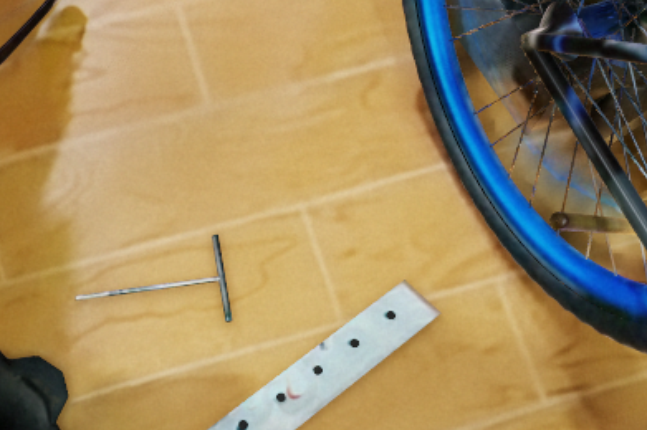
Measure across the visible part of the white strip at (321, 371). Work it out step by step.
Real span ≈ 5.6 cm
Edges: (307, 354), (339, 394)
Apparent span = √((339 − 307)² + (394 − 354)²) = 51 px
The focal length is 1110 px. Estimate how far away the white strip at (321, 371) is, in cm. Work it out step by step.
Distance from the camera = focal length × real span ÷ apparent span = 1110 × 5.6 ÷ 51 = 121.9 cm
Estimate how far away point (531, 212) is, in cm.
120.2
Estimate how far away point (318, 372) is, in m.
1.217
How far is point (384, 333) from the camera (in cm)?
123.5
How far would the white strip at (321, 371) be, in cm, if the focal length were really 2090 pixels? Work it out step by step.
Distance from the camera = focal length × real span ÷ apparent span = 2090 × 5.6 ÷ 51 = 229.5 cm
